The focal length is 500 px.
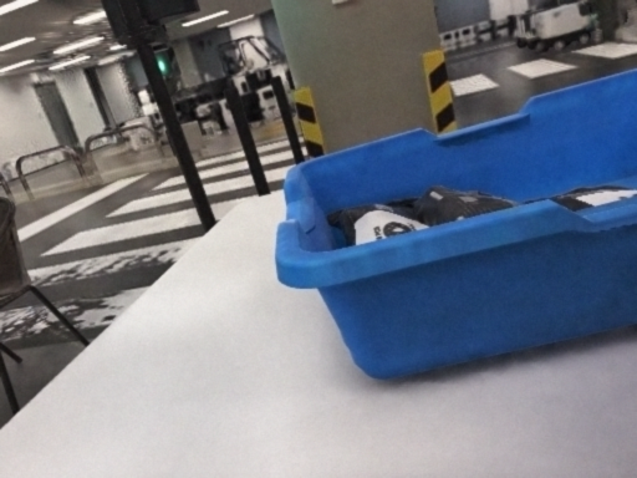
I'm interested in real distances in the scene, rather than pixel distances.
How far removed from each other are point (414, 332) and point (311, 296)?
0.141 m

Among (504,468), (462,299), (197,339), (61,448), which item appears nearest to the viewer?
(504,468)

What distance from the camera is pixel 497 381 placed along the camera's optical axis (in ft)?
0.741

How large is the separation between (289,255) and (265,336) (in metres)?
0.124

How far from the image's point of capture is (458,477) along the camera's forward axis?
0.184m

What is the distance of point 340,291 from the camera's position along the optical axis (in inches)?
8.47

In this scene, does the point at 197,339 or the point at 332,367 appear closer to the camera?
the point at 332,367

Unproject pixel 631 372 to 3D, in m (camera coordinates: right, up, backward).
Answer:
(0.130, -0.056, -0.209)

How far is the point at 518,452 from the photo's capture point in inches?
7.36

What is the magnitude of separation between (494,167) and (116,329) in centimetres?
32.9

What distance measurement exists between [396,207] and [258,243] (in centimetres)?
17.4

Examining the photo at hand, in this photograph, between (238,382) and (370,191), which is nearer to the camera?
(238,382)

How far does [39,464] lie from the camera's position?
25.9cm

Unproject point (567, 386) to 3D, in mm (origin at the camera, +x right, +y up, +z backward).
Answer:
(105, -62, -211)

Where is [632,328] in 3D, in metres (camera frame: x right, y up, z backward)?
(0.147, -0.042, -0.235)

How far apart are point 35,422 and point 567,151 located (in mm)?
422

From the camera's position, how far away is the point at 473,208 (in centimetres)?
29.3

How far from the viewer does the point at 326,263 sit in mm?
196

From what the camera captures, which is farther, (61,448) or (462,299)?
(61,448)

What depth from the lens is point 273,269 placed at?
42.9 centimetres

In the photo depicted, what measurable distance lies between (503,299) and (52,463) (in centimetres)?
23.7

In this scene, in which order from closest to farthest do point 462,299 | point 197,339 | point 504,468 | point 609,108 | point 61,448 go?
point 504,468
point 462,299
point 61,448
point 197,339
point 609,108

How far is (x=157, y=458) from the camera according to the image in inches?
9.40
